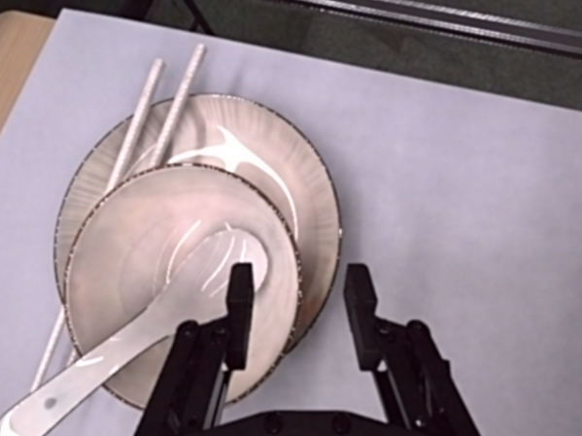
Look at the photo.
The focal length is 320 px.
| the white soup spoon at [205, 290] depth value | 19.6 centimeters |
| far object the spot at [480, 49] vs the spot at [119, 265] | the spot at [480, 49] |
| camera range to the white chopstick at [114, 180] | 19.9 centimeters |
| which farther the spot at [380, 202] or the spot at [12, 27] | the spot at [12, 27] |
| the spot at [281, 401] camera distance | 20.8 centimeters |
| the spot at [486, 337] depth estimate | 20.0 centimeters |
